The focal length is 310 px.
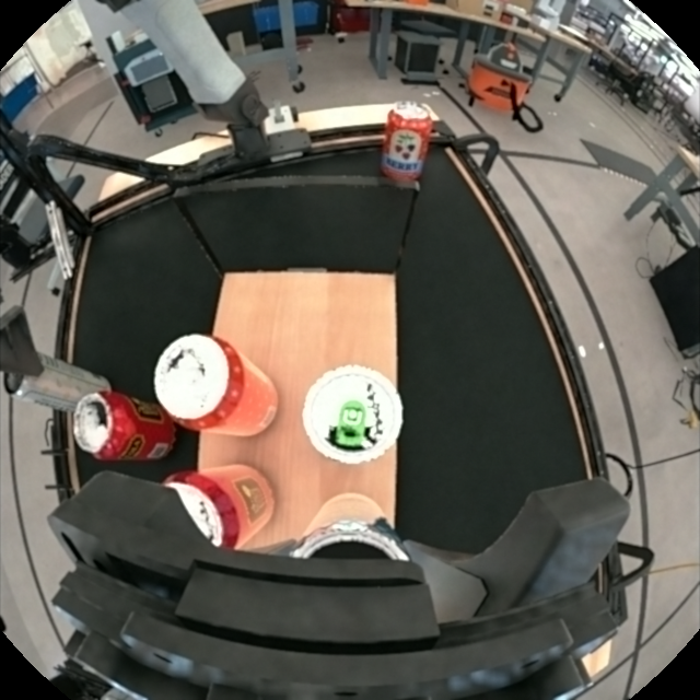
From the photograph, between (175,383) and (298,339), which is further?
(298,339)

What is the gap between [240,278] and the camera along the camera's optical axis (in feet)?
1.097

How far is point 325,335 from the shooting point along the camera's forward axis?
12.37 inches

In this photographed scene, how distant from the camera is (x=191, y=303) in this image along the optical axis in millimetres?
372

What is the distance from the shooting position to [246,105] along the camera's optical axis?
1.040ft

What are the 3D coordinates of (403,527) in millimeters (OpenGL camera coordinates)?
(58, -194, -295)

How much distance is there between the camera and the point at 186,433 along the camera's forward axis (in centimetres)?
32.2

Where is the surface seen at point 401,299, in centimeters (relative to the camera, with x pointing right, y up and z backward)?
(6.4, 6.3, -37.5)

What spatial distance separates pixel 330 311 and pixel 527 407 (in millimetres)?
266

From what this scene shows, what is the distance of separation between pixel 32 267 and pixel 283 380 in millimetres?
675

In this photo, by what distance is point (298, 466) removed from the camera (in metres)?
0.275

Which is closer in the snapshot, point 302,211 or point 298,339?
point 298,339

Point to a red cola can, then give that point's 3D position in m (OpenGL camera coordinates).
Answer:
(95,422), at (-0.229, -0.066, -0.206)

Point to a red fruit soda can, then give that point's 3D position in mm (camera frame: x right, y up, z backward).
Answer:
(412, 148), at (90, 288, -369)

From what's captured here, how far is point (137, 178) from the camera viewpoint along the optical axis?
0.465 m

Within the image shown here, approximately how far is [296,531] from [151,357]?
28.3 centimetres

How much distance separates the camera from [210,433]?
0.282 metres

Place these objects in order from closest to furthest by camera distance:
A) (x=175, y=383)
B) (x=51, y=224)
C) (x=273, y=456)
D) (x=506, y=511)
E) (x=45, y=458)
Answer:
1. (x=175, y=383)
2. (x=273, y=456)
3. (x=506, y=511)
4. (x=51, y=224)
5. (x=45, y=458)

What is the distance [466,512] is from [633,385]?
5.567 ft
